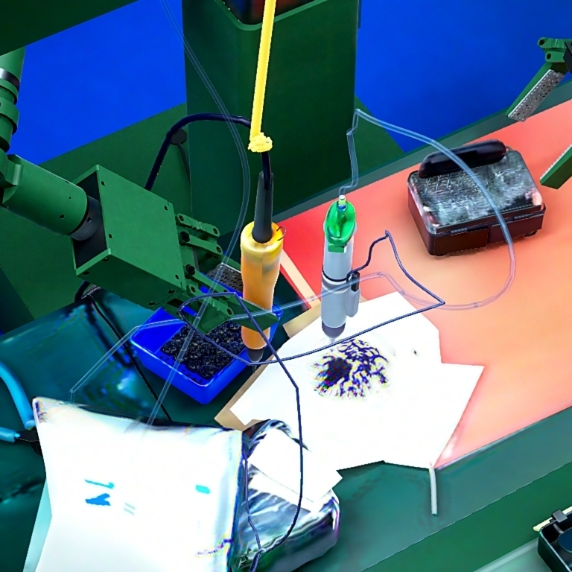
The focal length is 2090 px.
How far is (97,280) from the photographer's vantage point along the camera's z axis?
5.662 ft

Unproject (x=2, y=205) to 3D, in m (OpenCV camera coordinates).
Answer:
(-0.226, -0.064, 1.664)

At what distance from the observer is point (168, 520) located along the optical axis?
1.78 m

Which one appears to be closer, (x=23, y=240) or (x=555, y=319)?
(x=555, y=319)

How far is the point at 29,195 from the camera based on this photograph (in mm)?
1660

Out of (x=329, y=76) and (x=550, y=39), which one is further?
(x=329, y=76)

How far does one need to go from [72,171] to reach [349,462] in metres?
0.92

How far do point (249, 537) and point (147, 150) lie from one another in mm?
1015

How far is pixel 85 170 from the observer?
2712mm

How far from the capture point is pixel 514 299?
2046mm

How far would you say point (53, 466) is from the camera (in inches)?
71.03

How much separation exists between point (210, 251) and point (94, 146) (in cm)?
94.1

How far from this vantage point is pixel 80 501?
68.75 inches

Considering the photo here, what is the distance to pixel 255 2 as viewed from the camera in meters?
2.09

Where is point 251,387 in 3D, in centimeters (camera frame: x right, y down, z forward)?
(-3.3, 9.6, 197.2)

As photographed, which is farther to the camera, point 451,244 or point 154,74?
point 154,74

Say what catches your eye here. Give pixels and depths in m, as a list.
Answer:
- grey cylindrical dispenser [337,218]: 1.776 m
- white paper slip [268,459]: 1.862 m

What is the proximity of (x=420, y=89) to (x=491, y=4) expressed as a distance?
224 mm
